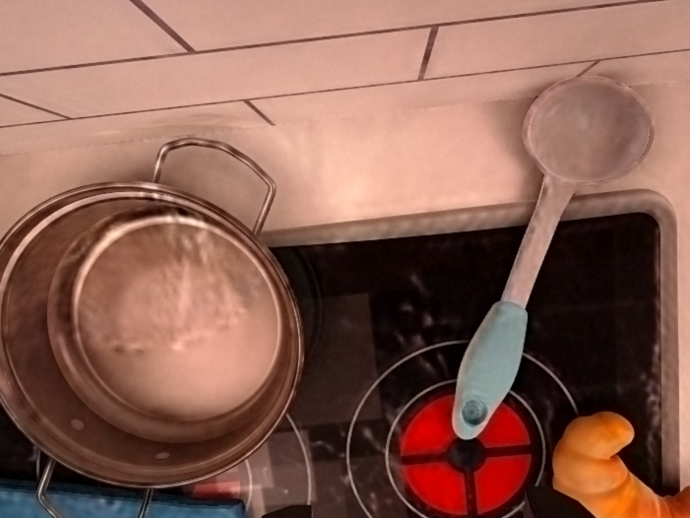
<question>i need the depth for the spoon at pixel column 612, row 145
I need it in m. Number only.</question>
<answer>0.162</answer>
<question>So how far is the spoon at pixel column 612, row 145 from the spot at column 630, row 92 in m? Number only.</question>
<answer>0.021</answer>
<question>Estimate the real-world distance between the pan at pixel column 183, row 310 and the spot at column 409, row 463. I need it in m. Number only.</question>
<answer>0.103</answer>
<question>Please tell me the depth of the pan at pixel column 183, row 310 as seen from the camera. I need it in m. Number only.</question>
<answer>0.179</answer>
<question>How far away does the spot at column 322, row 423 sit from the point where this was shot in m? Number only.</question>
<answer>0.179</answer>
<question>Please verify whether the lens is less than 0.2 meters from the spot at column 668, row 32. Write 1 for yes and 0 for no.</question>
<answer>1</answer>
